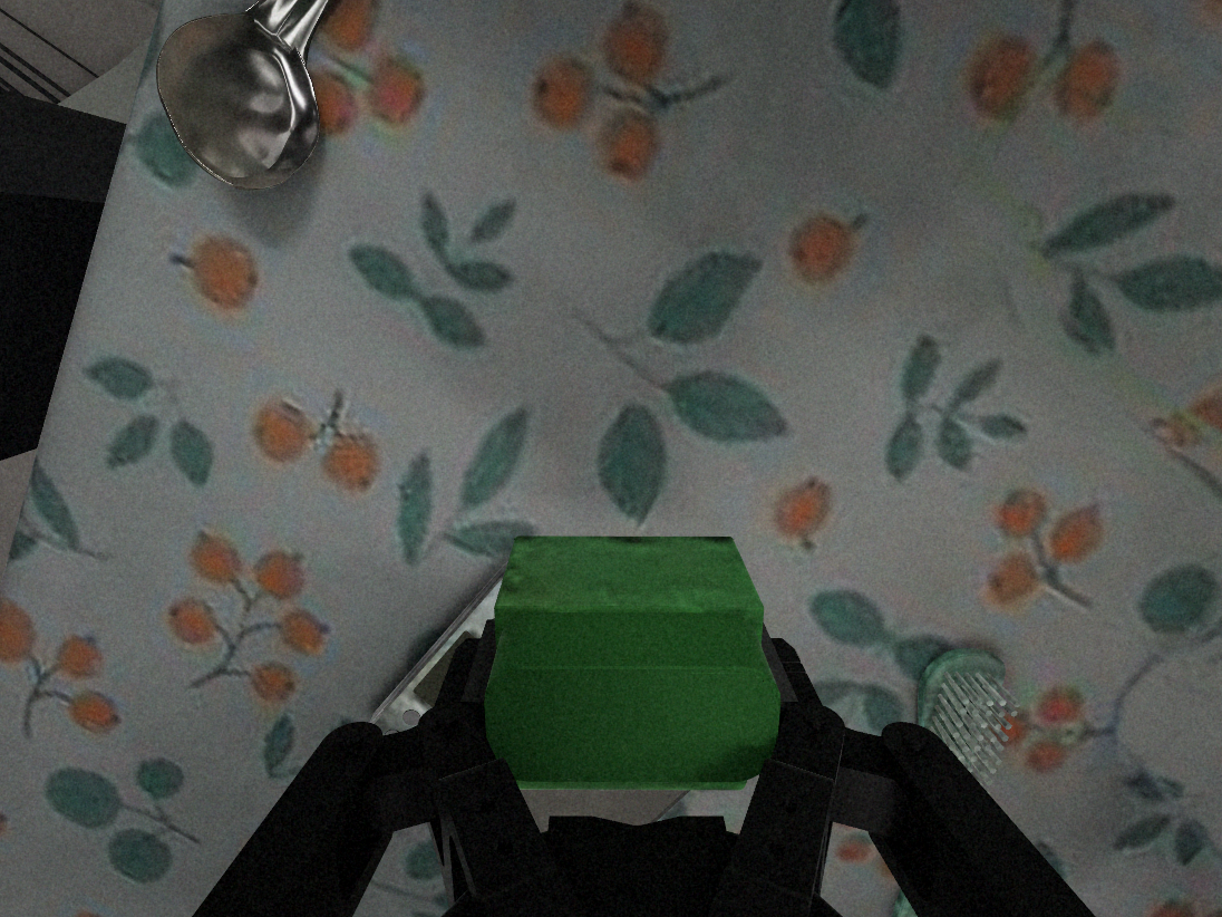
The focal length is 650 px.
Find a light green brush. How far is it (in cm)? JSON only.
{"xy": [956, 686], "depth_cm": 26.4}
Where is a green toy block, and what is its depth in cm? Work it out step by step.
Pixel: (593, 614)
Endpoints: (494, 662), (768, 663)
Apparent size = √((768 − 494)² + (663 − 662)²) = 274 px
Physical size ≈ 5.6 cm
Depth = focal length × physical size ÷ apparent size = 650 × 5.6 ÷ 274 = 13.3 cm
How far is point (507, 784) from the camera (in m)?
0.114
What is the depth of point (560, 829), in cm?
11.3
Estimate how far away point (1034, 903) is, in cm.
9.8
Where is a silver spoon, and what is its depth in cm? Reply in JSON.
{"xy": [236, 109], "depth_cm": 20.4}
